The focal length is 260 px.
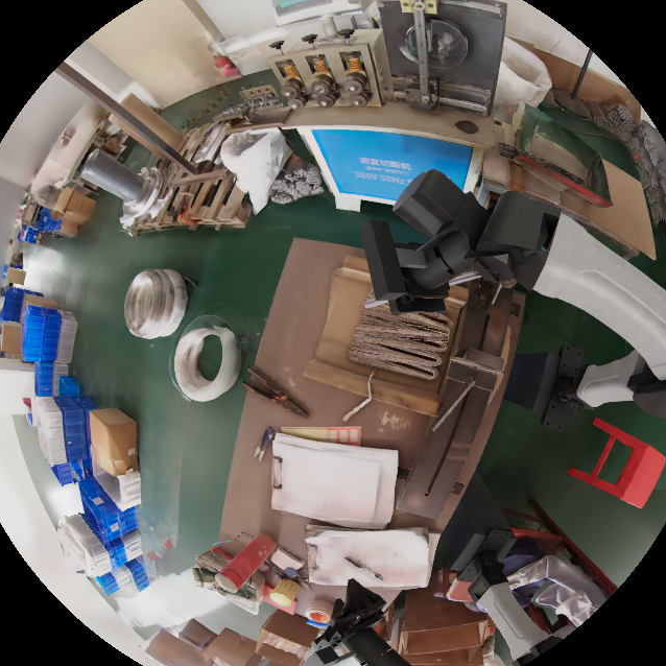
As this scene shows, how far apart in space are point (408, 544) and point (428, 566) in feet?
0.40

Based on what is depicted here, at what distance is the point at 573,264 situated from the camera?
141 mm

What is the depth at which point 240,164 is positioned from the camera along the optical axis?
1.10 m

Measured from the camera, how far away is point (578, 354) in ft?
1.43

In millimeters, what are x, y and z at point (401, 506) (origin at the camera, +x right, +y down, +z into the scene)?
(150, 381, 479)

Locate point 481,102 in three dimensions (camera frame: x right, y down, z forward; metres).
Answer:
(0.478, -0.740, 0.520)

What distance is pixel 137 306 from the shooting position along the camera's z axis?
155.2 centimetres

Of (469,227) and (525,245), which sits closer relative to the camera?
(525,245)

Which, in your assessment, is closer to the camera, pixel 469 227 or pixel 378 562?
pixel 469 227

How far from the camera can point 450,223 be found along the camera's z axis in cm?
21.8

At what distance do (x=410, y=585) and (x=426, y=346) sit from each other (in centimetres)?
64.9

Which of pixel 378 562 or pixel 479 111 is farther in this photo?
pixel 479 111

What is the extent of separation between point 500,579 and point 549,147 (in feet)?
4.29

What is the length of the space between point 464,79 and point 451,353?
82.8cm

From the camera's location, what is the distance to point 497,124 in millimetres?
648

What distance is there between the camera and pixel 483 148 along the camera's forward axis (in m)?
0.61

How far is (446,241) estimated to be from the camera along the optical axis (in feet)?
0.87

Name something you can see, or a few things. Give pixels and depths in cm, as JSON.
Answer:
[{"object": "clipboard", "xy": [390, 555], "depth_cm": 47.9}, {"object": "yellow cylinder", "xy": [289, 587], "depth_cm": 52.6}]
